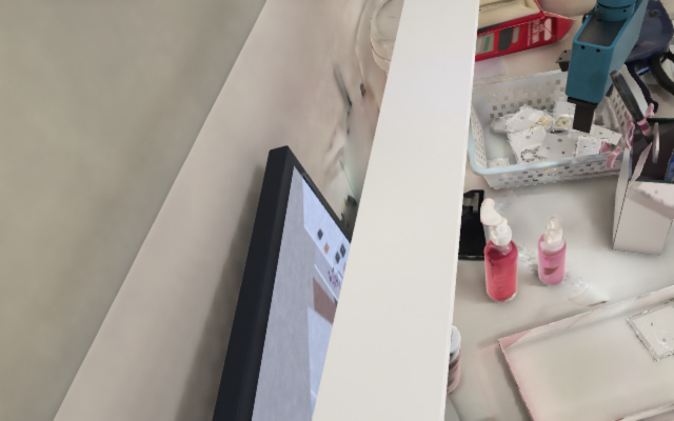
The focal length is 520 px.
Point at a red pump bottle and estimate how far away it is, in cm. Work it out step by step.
Position in the image: (496, 281)
Endpoints: (485, 270), (517, 270)
Span in the image = 517 - 485 = 32 px
True span ≈ 3.8 cm
Depth = focal length * true span / span in the image = 520 * 3.8 / 32 = 61.8 cm
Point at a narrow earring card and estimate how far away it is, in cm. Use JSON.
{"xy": [615, 138], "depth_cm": 77.4}
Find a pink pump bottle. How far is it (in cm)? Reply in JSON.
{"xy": [557, 273], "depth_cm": 67.0}
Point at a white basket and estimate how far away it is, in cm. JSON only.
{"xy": [493, 145], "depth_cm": 86.5}
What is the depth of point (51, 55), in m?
0.313
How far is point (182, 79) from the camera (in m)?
0.429
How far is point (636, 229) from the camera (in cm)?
65.5
